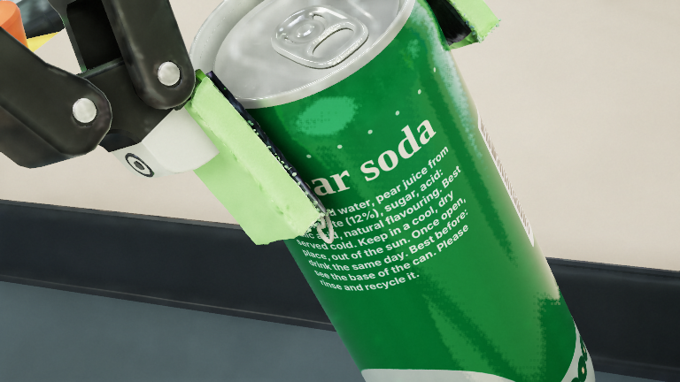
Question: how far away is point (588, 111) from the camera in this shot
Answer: 22.6 in

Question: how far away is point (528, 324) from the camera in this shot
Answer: 14.8 in

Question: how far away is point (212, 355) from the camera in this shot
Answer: 21.7 in

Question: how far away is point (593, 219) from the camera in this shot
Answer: 20.9 in

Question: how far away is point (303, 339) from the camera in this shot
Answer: 21.2 in

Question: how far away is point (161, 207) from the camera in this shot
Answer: 25.0 in

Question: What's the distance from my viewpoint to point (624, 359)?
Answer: 18.7 in

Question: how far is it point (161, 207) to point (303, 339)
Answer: 4.7 in

